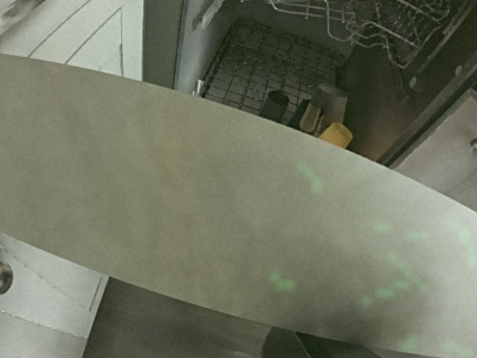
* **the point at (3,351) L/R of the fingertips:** left
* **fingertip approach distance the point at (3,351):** 12.6 cm
